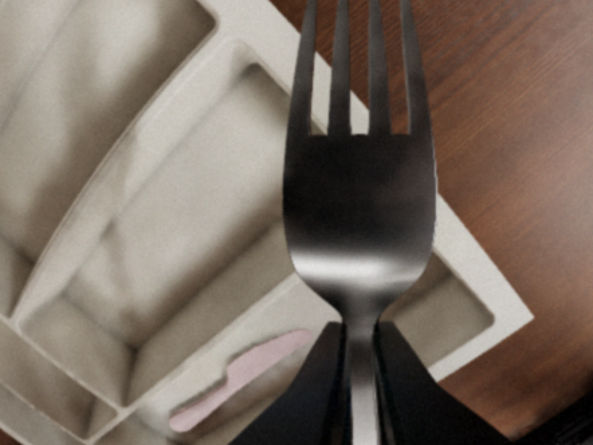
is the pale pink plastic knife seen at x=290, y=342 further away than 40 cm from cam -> No
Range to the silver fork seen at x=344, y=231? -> Approximately 7.2 cm
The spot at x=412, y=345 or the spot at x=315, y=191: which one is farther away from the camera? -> The spot at x=412, y=345
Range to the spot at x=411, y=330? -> Approximately 25.1 cm
